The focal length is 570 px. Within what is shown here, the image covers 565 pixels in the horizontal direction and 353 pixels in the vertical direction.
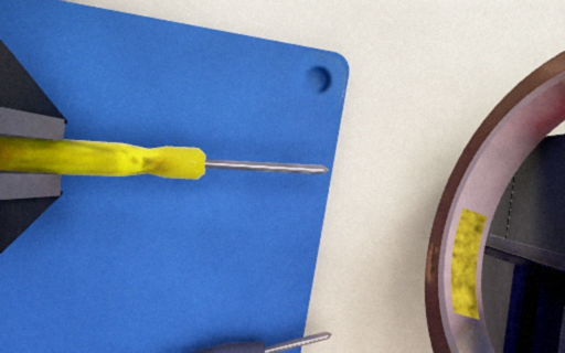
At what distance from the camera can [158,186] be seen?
18.2cm

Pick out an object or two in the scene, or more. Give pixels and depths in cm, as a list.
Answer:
- small yellow handled screwdriver [65, 153]: 15.5 cm
- brown tape roll [532, 118]: 14.0 cm

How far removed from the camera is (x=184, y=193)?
0.597 feet

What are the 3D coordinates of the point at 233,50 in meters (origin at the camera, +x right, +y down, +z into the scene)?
(-0.016, -0.040, 0.182)

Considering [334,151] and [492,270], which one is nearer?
[492,270]

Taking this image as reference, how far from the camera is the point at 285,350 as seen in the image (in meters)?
0.18

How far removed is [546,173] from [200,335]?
0.11m

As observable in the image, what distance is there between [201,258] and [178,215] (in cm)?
1.6

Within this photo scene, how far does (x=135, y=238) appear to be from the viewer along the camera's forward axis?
0.595 ft

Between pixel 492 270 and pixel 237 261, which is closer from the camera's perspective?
pixel 492 270

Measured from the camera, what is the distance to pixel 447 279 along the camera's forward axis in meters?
0.14

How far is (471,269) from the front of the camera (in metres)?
0.15

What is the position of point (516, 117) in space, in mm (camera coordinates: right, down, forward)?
(57, -14, 139)

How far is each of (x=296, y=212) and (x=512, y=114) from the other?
7.3 centimetres

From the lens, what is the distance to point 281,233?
184 mm

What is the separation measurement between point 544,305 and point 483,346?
2.0cm

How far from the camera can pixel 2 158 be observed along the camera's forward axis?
0.15m

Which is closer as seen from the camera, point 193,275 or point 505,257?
point 505,257
